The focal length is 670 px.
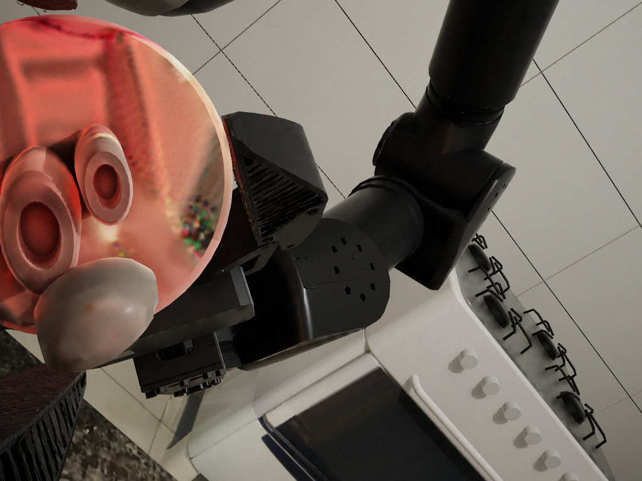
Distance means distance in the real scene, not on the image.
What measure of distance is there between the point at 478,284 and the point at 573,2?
30.32 inches

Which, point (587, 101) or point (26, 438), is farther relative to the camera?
point (587, 101)

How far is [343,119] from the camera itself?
1881 millimetres

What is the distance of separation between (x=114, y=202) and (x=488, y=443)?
1.535 m

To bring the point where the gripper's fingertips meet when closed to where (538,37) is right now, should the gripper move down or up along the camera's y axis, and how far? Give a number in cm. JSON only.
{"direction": "up", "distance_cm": 15.2}

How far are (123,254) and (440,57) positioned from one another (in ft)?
1.576

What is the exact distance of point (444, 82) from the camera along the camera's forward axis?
0.596 m

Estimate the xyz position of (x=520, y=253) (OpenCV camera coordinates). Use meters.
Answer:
(0.605, 0.039, 2.048)

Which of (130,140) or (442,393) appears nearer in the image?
(130,140)

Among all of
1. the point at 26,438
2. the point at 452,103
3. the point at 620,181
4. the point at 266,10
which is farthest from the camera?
the point at 620,181

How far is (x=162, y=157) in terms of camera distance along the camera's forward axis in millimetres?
167

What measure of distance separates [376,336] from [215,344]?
1.134 metres

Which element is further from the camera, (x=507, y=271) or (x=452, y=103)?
(x=507, y=271)

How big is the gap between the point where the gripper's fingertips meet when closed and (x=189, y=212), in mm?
46

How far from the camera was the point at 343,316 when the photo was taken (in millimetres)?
415

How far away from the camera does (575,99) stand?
182.5cm

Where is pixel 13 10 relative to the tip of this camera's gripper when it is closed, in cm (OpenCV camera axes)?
(-74.8, -59.3, 158.5)

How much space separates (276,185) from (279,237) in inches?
2.01

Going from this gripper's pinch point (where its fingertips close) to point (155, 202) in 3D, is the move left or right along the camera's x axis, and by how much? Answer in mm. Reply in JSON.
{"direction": "right", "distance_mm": 25}

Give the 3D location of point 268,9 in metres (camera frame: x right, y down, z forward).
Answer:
(-0.138, -0.603, 1.753)

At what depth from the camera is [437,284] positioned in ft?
2.063

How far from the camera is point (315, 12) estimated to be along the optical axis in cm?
175.2

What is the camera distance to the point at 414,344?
142.9 cm

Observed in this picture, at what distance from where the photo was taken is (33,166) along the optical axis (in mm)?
143

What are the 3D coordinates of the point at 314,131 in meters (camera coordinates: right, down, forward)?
(-0.019, -0.308, 1.900)

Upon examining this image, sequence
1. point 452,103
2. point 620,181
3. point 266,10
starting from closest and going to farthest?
point 452,103 < point 266,10 < point 620,181

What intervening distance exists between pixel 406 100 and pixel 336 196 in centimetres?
34.7
